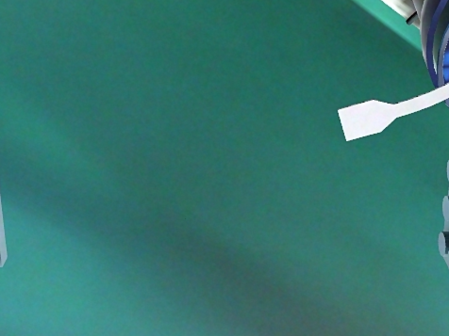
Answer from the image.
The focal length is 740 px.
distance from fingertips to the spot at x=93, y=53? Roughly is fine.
Around 25 centimeters.
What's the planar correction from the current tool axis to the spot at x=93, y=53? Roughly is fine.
6 centimeters left, 6 centimeters down.
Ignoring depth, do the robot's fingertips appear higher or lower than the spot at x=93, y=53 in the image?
Lower.
